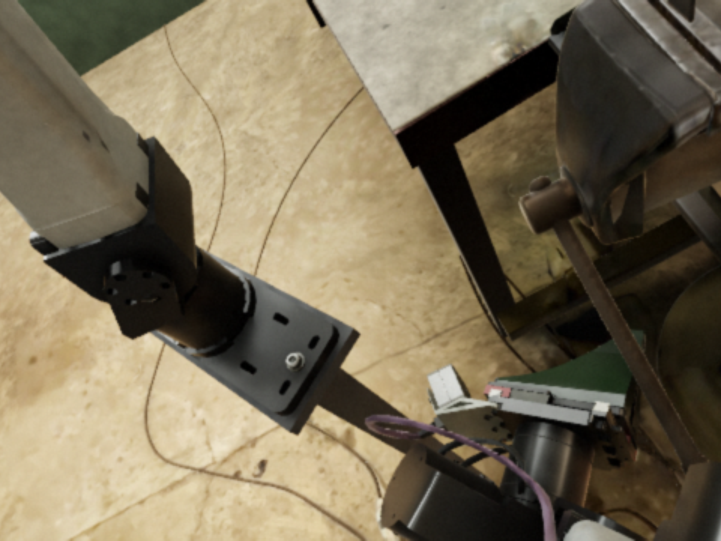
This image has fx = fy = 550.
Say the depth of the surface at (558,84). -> about 35.9 cm
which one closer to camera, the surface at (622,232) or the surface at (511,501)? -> the surface at (511,501)
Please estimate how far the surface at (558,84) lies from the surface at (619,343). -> about 18.4 cm
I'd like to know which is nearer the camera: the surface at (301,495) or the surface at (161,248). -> the surface at (161,248)
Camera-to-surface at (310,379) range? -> about 36.5 cm
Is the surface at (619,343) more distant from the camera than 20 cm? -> yes
